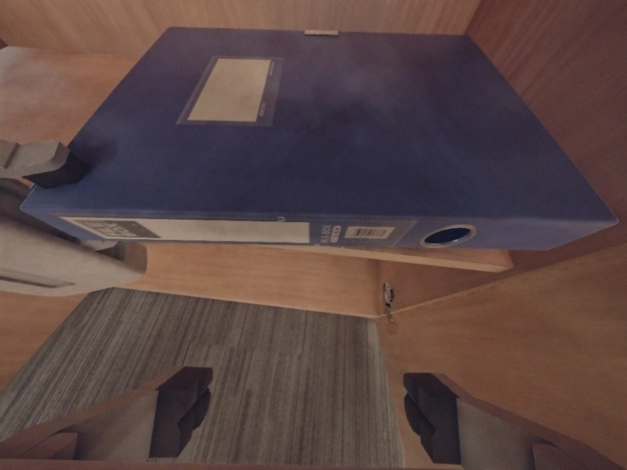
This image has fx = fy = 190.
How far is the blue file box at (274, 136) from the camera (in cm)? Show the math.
Physical size ≈ 31.1 cm
Endpoints: (77, 132), (557, 143)
Size in pixels = √((557 − 77)² + (143 − 132)²) = 480 px
Distance from the camera = focal length × physical size ÷ size in pixels = 190 × 31.1 ÷ 480 = 12.3 cm
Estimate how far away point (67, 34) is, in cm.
35.6
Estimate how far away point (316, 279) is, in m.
0.585
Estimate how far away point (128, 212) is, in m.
0.097
